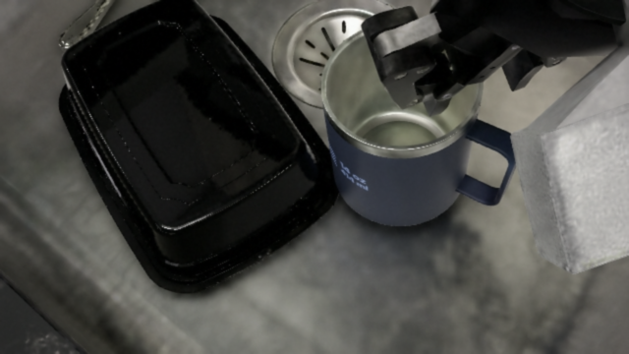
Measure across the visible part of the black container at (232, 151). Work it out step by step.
Real size ≈ 20.6 cm
Edge pixels: (120, 17), (265, 258)
Size in the image = √((265 - 120)² + (258 - 17)²) = 281 px
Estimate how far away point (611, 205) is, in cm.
14.6
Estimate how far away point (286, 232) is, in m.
0.40
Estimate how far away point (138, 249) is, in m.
0.40
